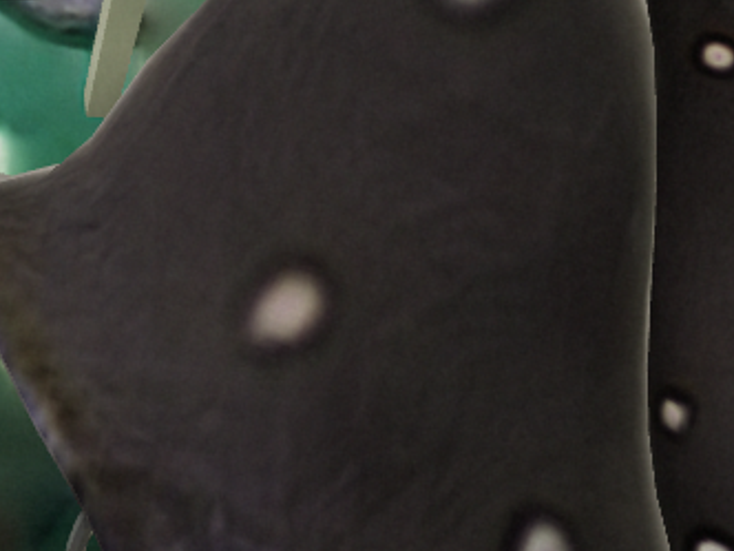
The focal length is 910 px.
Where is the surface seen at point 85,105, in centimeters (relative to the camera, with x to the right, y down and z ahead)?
(-35.8, -21.7, 120.9)

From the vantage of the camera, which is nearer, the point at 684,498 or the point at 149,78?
the point at 149,78

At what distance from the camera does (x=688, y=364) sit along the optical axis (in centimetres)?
13.3

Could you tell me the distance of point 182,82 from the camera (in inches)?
2.45

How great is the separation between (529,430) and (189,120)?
3.3 cm

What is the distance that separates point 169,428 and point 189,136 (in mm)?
21

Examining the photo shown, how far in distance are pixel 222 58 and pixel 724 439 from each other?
10.2 centimetres

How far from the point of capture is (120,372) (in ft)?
0.224

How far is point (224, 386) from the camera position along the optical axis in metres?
0.063

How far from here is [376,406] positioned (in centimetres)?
6.1

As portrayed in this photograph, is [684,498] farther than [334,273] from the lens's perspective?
Yes

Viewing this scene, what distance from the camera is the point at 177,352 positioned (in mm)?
65

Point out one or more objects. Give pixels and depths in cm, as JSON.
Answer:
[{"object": "grey cable", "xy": [80, 543], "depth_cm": 39.8}]

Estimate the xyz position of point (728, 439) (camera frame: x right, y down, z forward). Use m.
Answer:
(0.054, 0.025, 0.131)

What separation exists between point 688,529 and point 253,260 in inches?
3.84

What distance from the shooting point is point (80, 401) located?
72 millimetres

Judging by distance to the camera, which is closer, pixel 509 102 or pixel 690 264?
pixel 509 102

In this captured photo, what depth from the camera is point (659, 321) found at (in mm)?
133
